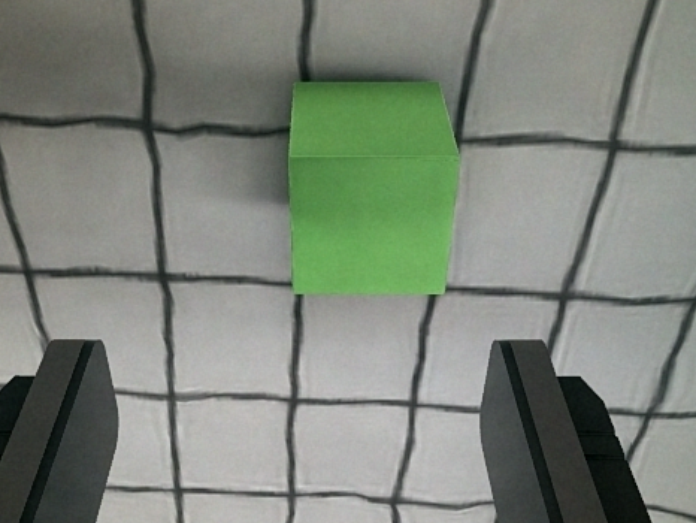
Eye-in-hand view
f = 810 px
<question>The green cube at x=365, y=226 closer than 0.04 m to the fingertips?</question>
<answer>no</answer>
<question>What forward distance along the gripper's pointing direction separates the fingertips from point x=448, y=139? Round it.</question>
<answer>about 0.06 m</answer>
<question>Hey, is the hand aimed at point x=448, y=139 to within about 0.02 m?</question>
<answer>no</answer>
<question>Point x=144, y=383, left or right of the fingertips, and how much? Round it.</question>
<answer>left by 0.05 m</answer>
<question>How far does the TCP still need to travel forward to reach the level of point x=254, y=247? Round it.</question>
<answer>about 0.09 m</answer>
